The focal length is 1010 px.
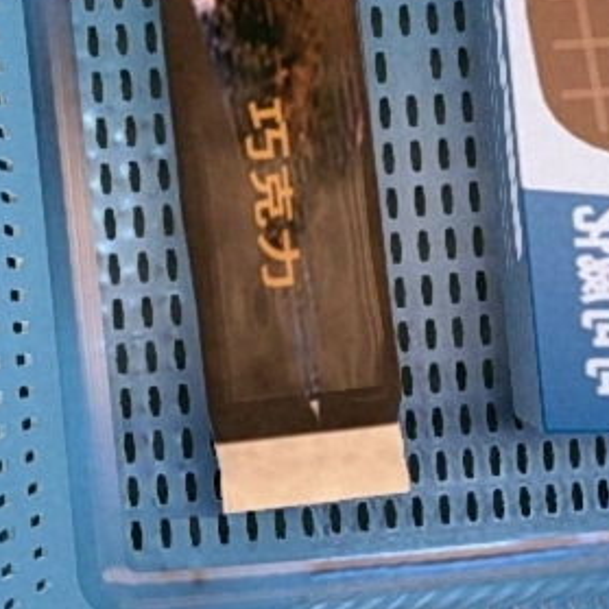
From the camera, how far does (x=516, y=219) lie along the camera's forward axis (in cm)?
23.4

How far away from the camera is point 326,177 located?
0.772 ft

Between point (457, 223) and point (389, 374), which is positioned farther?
point (457, 223)

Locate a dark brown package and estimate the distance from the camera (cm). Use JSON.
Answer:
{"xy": [280, 153], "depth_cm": 23.6}

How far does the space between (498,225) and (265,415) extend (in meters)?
0.082

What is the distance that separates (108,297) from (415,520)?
102 mm

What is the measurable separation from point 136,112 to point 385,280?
8.4cm

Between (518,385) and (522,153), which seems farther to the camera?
(518,385)

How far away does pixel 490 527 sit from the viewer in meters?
0.268

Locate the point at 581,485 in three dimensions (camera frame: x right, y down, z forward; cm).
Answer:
(7.5, 4.9, 26.8)

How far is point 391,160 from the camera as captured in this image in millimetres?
276

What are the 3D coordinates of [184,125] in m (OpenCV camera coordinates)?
(-0.027, -0.041, 0.237)

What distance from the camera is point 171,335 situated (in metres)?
0.270

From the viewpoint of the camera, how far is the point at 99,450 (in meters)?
0.269

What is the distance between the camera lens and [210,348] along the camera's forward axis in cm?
23.6

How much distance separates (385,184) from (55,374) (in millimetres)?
99

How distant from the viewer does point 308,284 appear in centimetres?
23.4
